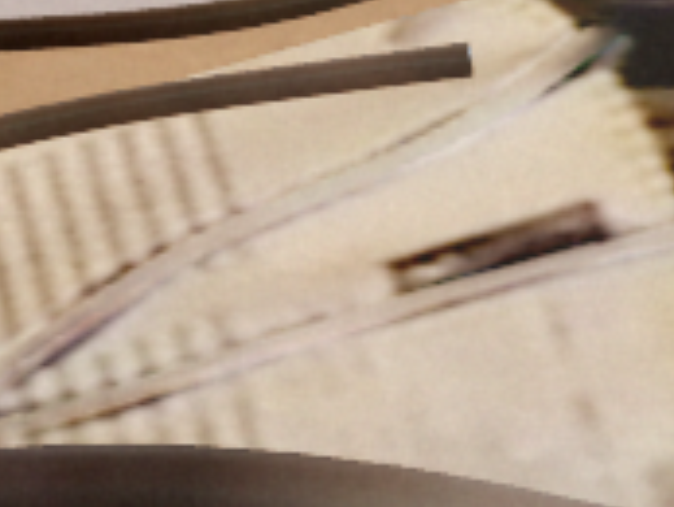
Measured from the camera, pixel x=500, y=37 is 14.5 inches away.
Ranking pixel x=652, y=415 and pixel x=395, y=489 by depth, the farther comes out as pixel x=652, y=415.
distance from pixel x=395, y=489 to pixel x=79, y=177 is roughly 3.9 inches
